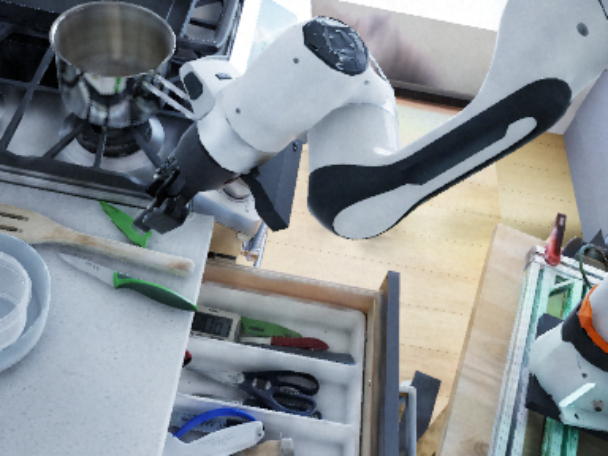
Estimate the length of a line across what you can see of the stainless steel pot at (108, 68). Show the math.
Physical size ~ 15.8 cm
Edges: (58, 78), (170, 56)
Apparent size = sqrt((170 - 58)**2 + (78 - 56)**2) = 114 px
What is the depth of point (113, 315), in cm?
90.0
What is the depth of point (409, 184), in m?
0.660
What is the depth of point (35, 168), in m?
0.988
